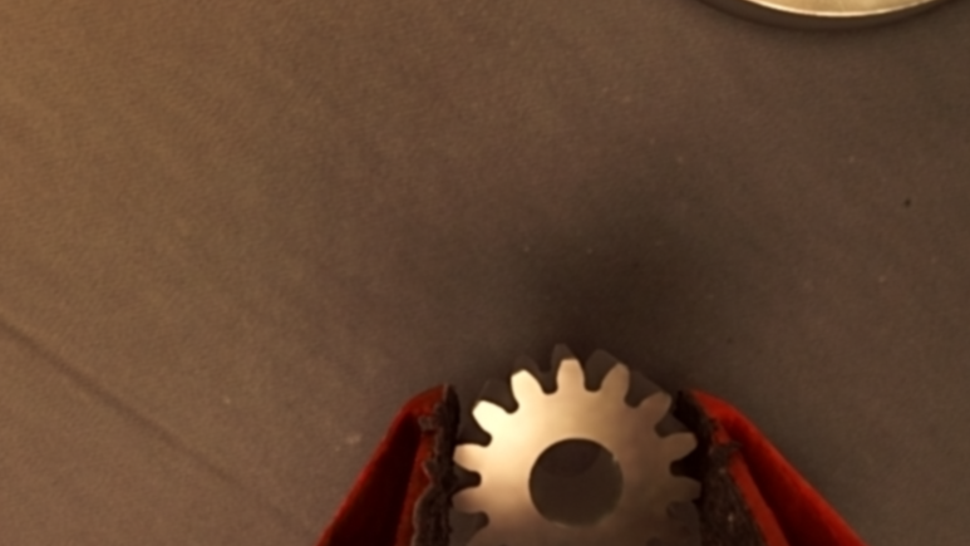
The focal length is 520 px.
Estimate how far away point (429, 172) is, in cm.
12.8
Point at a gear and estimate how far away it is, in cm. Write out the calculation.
Location: (508, 423)
Edge pixels: (471, 412), (671, 543)
Span in the image = sqrt((671 - 471)^2 + (543 - 412)^2) = 239 px
True span: about 4.0 cm
Depth = focal length * true span / span in the image = 520 * 4.0 / 239 = 8.7 cm
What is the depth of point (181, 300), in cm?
13.1
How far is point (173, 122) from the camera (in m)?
0.13
